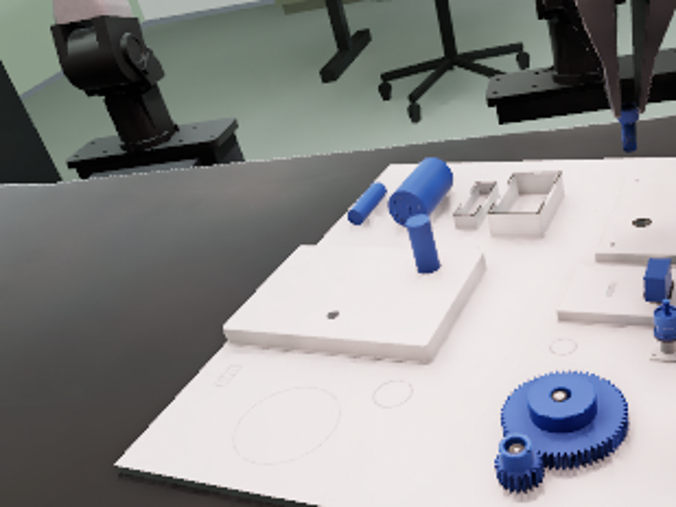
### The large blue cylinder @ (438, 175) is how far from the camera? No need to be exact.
24 inches

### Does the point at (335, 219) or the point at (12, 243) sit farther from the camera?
the point at (12, 243)

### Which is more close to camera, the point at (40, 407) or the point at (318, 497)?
the point at (318, 497)

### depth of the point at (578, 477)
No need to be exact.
13 inches

